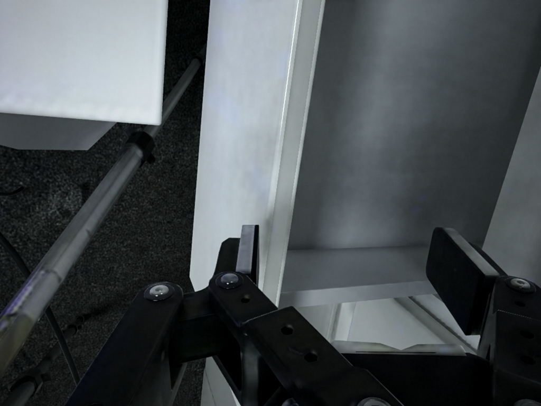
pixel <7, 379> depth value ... 105 centimetres
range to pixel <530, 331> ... 9 centimetres
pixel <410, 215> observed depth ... 40 centimetres
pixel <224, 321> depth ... 10 centimetres
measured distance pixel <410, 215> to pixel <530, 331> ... 32 centimetres
